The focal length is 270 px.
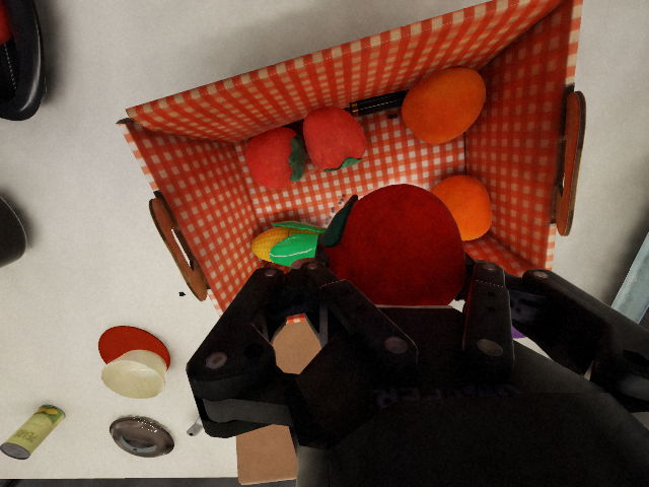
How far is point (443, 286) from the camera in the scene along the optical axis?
0.120 metres

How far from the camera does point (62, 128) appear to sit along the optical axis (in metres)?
0.268

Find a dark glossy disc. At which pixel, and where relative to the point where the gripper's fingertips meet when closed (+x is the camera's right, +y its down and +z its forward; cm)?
(122,433), offset (-38.6, 32.8, 29.6)

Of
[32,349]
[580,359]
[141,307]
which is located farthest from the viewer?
[32,349]

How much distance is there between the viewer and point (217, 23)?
0.740 feet

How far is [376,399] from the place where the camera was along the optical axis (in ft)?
0.218

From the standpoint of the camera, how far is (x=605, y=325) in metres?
0.086

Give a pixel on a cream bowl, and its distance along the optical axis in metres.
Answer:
(127,375), 0.392 metres

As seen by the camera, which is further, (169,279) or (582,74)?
(169,279)

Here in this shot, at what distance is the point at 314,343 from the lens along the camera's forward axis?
31.3cm

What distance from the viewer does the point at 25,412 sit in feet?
1.577

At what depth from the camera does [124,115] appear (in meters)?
0.260

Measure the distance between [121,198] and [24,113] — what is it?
3.79 inches

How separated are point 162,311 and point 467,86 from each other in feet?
1.355

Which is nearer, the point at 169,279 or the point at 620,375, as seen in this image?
the point at 620,375

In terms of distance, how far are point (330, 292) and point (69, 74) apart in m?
0.328

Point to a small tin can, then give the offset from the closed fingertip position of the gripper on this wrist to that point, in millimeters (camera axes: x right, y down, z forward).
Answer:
(17,448), offset (-507, 315, 244)

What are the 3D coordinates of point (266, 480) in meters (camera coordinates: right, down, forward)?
(-0.060, 0.244, 0.279)

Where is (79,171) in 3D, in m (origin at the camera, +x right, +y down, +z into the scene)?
(-0.259, -0.076, 0.286)

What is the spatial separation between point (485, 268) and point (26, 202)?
0.450m

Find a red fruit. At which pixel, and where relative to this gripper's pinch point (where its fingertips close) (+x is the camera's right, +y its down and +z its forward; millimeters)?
[329,129], offset (-32, -88, 35)

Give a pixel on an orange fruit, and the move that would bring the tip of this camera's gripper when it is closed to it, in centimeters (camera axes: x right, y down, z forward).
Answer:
(426,111), offset (3.7, -9.5, 2.0)
